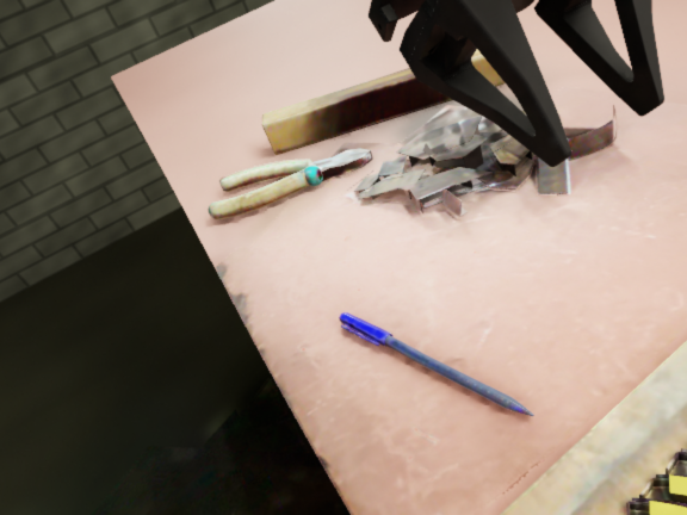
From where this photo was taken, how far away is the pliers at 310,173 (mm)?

572

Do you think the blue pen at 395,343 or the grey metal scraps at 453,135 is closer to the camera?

blue pen

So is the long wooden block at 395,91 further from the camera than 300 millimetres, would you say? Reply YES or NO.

YES.

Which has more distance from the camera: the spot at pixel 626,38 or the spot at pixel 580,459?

spot at pixel 580,459

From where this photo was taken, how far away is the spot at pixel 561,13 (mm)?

269

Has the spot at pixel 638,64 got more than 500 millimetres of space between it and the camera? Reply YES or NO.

NO.

